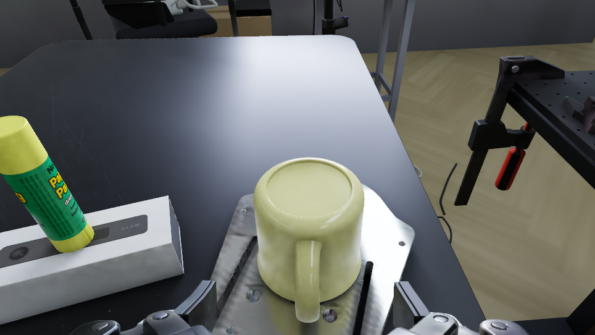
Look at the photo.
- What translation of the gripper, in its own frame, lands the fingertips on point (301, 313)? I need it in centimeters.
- 0.4 cm to the left, 3.6 cm down, 4.9 cm forward.
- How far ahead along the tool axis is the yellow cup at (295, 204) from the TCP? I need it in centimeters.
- Approx. 7.5 cm.
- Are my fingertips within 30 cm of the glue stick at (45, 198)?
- Yes.
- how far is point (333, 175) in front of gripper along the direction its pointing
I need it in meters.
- Approx. 0.103 m.
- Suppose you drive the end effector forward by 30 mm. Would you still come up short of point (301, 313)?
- Yes.
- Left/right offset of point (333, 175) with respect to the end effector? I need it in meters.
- 0.019 m to the right.
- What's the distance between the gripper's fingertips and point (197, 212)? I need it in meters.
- Approx. 0.248 m.
